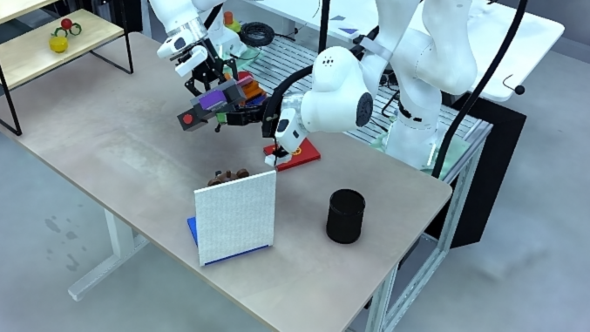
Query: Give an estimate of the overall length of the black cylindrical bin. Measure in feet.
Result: 0.4 ft
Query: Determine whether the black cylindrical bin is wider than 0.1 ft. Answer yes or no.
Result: yes
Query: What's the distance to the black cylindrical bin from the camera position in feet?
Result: 4.2 ft
